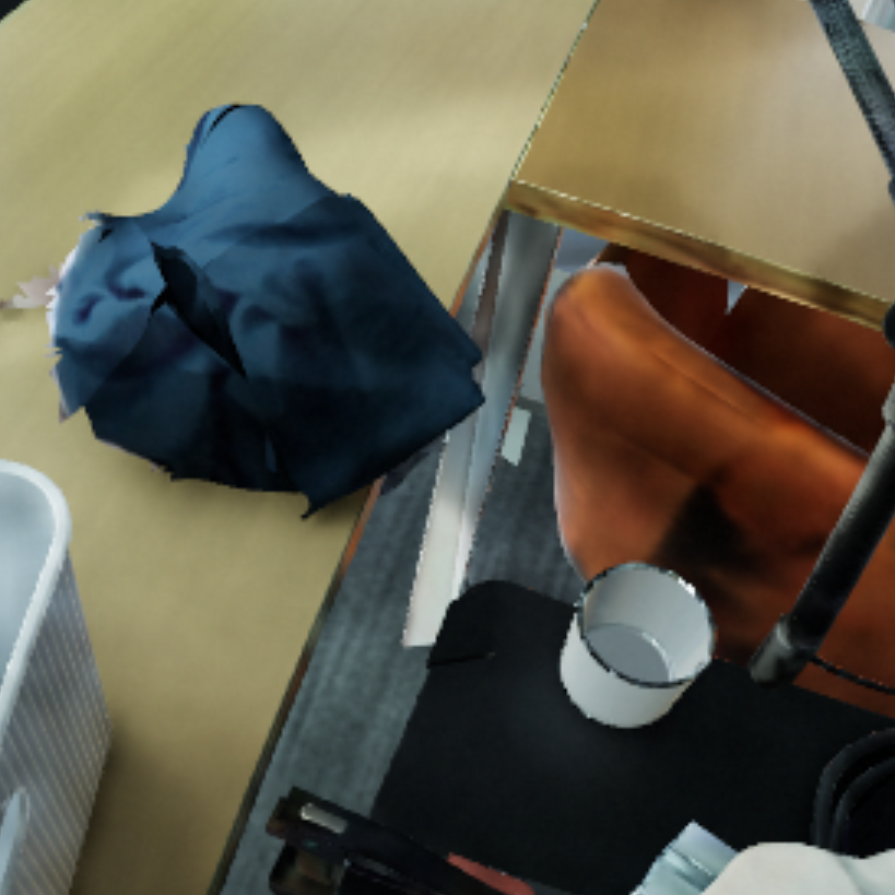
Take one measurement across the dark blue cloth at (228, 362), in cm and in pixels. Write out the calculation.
Real size ~ 16.9 cm
Opposite edges: (136, 455), (375, 216)
Apparent size = sqrt((375 - 136)**2 + (455 - 216)**2) = 338 px
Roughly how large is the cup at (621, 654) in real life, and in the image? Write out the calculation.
Real size ~ 7.7 cm
Opposite edges: (574, 707), (688, 580)
Apparent size = sqrt((688 - 574)**2 + (707 - 580)**2) = 171 px
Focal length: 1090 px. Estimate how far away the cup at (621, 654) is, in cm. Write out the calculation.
Distance from the camera = focal length * real size / apparent size = 1090 * 7.7 / 171 = 49.1 cm
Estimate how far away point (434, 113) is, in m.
0.798
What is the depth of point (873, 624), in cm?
73.1
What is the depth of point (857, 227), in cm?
83.1
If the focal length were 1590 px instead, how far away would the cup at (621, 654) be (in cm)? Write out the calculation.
Distance from the camera = focal length * real size / apparent size = 1590 * 7.7 / 171 = 71.6 cm
